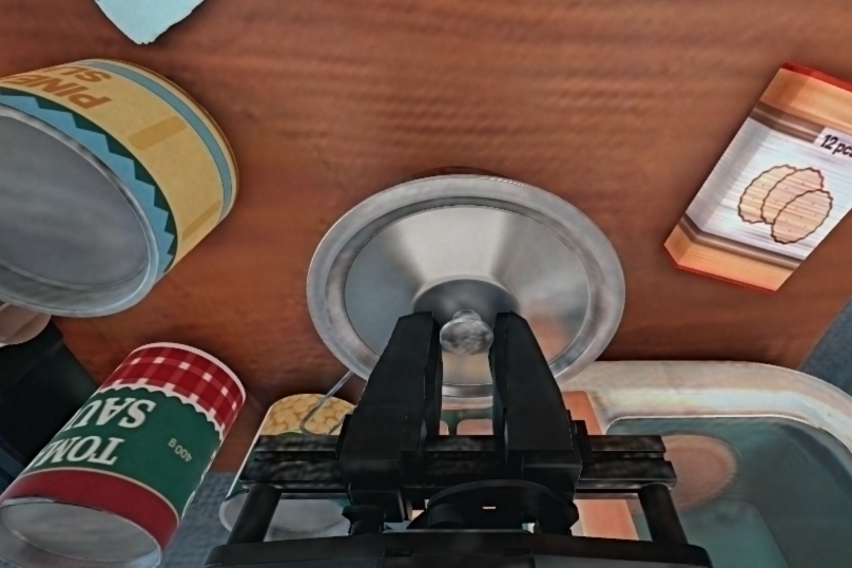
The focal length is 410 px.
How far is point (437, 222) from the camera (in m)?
0.113
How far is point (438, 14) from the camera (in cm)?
12.9
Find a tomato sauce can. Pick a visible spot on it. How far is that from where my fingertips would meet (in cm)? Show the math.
Where the fingertips would meet: pixel (467, 337), depth ~ 13.5 cm
Tomato sauce can: pixel (133, 443), depth ~ 17.0 cm
Forward = object depth - fingertip depth = 17.0 - 13.5 = 3.5 cm
Right of the fingertips ~ -13.9 cm
Down from the fingertips ~ 5.0 cm
Total distance = sqrt(forward**2 + right**2 + down**2) = sqrt(3.5**2 + (-13.9)**2 + 5.0**2) = 15.2 cm
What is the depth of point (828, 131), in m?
0.134
